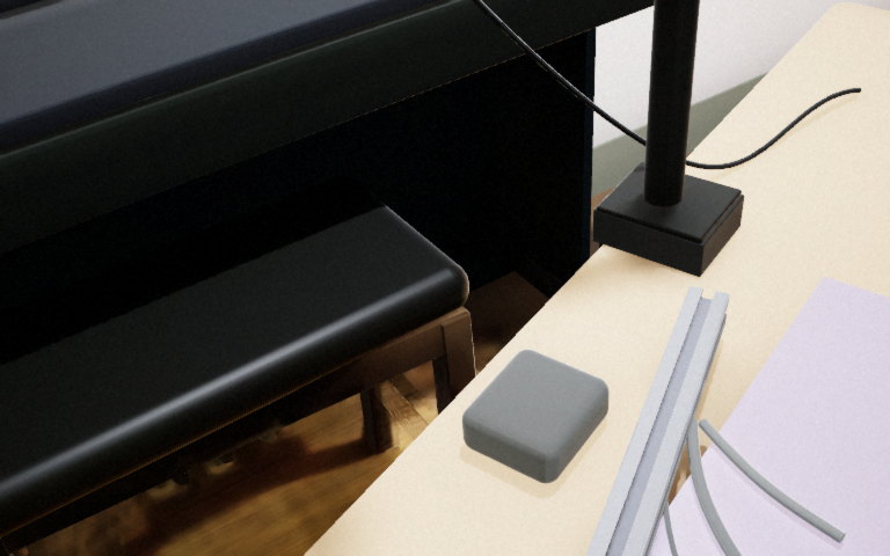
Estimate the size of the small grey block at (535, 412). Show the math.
Real size ~ 6.5 cm
Endpoints: (484, 388), (587, 438)
Size in pixels = sqrt((587 - 484)**2 + (438 - 388)**2) = 114 px
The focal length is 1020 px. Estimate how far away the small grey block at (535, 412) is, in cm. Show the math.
Distance from the camera = focal length * real size / size in pixels = 1020 * 6.5 / 114 = 58.2 cm
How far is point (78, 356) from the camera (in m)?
1.078
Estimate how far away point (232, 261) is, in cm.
119.4
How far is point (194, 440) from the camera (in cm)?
104.1
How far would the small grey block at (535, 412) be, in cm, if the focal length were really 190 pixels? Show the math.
Distance from the camera = focal length * real size / size in pixels = 190 * 6.5 / 114 = 10.8 cm
